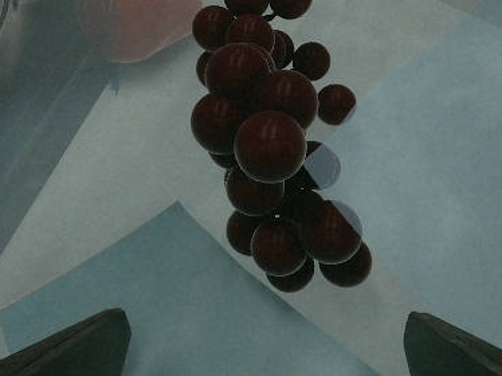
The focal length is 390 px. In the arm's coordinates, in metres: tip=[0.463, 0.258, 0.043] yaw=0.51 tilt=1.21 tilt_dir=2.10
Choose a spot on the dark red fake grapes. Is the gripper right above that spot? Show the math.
Dark red fake grapes: at (227, 124)
Spot straight below the gripper: (271, 338)
Offset right in the picture: about -0.012 m
Offset up in the picture: about 0.047 m
Picture right, in the arm's axes = (cos(yaw), sin(yaw)) = (cos(0.51), sin(0.51)) = (0.873, 0.488)
Picture up, in the arm's axes = (-sin(yaw), cos(yaw)) = (-0.488, 0.873)
Move = offset right * picture right + offset up * picture up = -0.012 * (0.873, 0.488) + 0.047 * (-0.488, 0.873) = (-0.033, 0.035) m
New position = tip + move = (0.463, 0.258) + (-0.033, 0.035) = (0.430, 0.293) m
Length of the move = sqrt((-0.033)^2 + 0.035^2) = 0.048 m
Lined up (within 0.02 m)? 0.048 >= 0.02, so no
